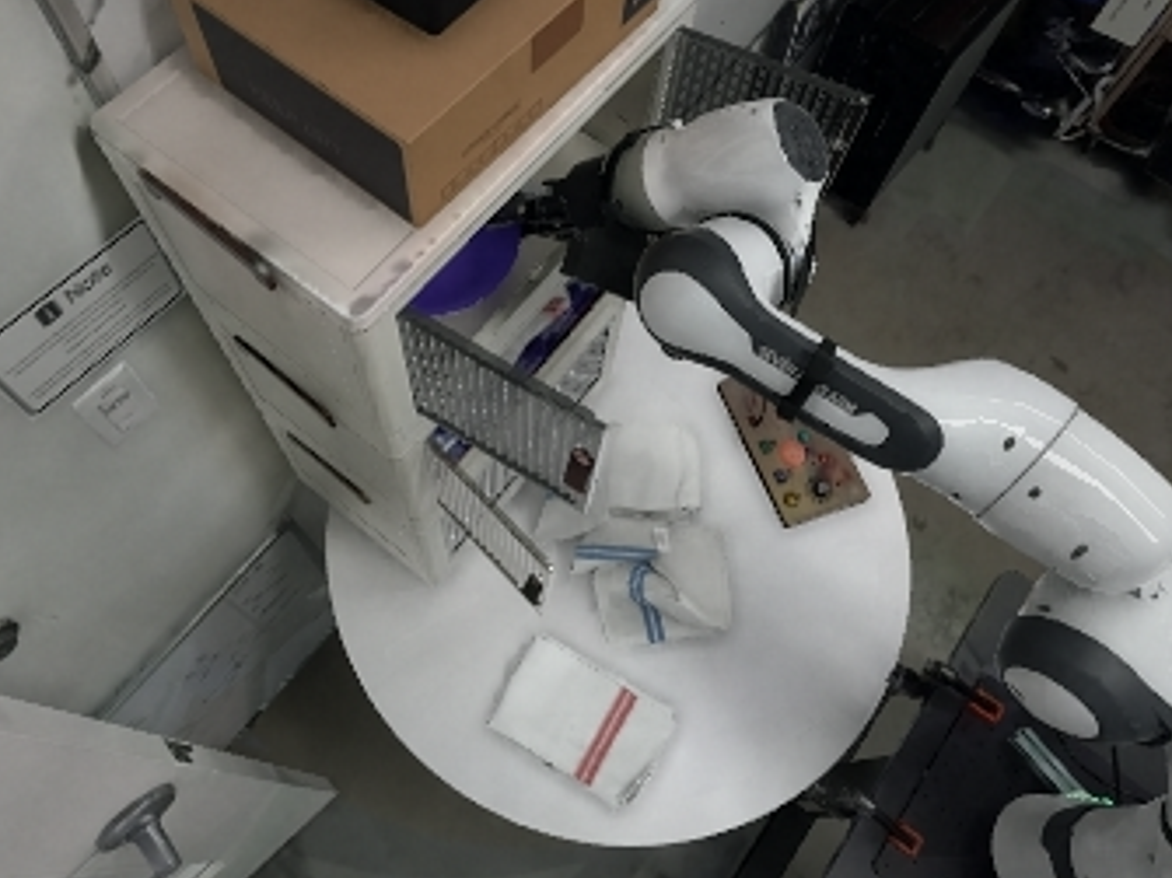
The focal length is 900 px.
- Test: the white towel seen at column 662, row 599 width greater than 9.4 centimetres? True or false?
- True
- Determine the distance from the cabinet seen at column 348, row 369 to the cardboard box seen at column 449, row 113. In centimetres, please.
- About 24 centimetres
